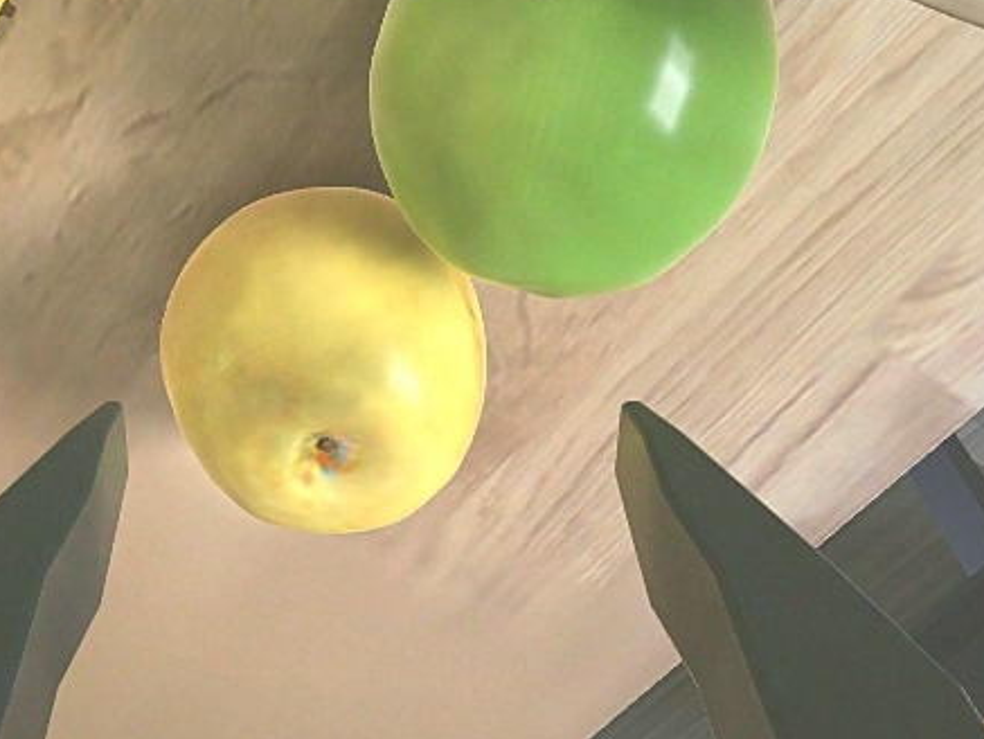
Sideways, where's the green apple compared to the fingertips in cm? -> right: 4.3 centimetres
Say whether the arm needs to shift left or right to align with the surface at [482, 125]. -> right
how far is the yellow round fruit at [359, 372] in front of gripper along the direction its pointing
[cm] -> 3.8 centimetres
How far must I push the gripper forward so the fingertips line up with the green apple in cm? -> 2.4 centimetres
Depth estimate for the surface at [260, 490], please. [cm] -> 26.3 centimetres
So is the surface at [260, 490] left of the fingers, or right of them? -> left
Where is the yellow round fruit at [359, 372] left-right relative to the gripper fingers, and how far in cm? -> left: 0.2 centimetres
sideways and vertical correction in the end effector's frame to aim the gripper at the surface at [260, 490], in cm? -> left: 2.3 centimetres; down: 3.7 centimetres
